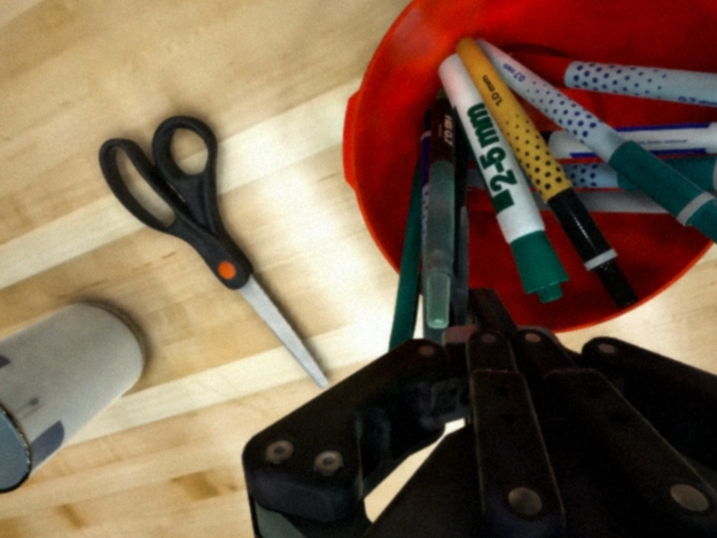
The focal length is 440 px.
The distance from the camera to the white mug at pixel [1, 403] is 22.5 centimeters.
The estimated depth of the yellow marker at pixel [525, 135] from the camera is 17.2 centimeters.
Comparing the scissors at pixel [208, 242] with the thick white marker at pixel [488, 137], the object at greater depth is the scissors.
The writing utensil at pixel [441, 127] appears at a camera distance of 19.3 centimeters.
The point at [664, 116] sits 17.4 centimeters from the camera.
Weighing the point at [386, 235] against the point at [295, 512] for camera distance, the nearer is the point at [295, 512].
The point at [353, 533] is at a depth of 7.7 centimeters.
